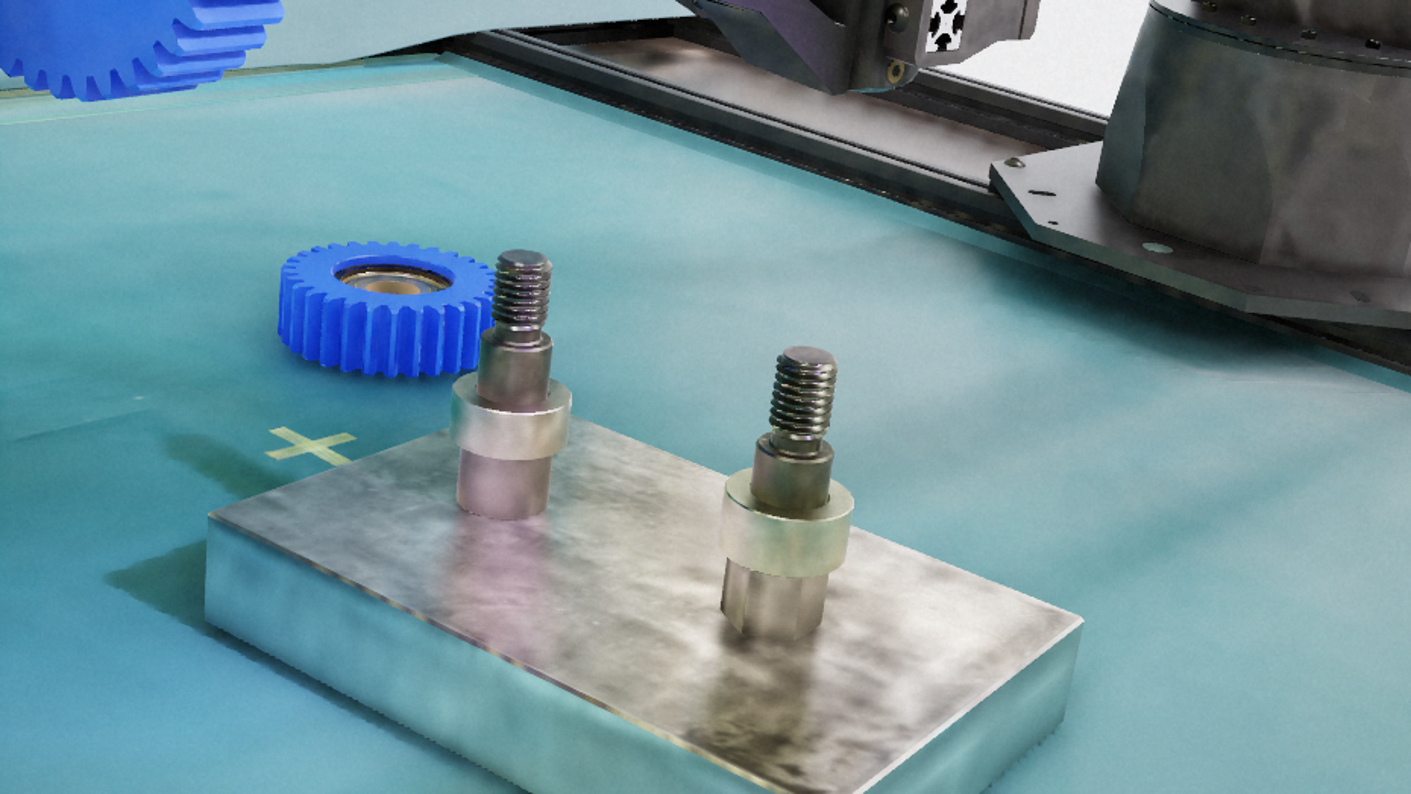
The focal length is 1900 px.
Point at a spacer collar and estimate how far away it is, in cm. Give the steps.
Pixel: (533, 421)
Edges: (450, 412), (568, 422)
Apparent size = √((568 - 450)² + (422 - 412)²) = 118 px
True size ≈ 2.4 cm
Distance from the camera = focal length · true size / apparent size = 1900 · 2.4 / 118 = 38.6 cm
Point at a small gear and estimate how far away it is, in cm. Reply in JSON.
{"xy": [348, 311], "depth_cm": 52.3}
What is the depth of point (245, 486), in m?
0.454
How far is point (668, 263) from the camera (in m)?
0.666
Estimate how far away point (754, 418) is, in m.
0.539
